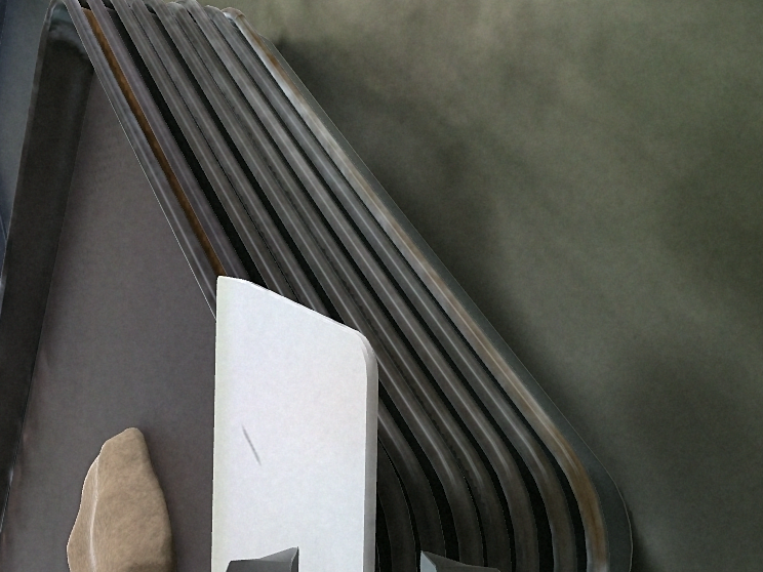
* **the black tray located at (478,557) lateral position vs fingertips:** right: 34 millimeters
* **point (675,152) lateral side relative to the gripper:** right
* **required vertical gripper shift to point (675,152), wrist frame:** up: 103 millimeters
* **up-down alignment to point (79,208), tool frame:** up: 99 millimeters
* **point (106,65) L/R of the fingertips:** left
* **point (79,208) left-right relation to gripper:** left
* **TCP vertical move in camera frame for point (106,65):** up
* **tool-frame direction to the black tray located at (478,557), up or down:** down
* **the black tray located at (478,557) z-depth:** 272 millimeters
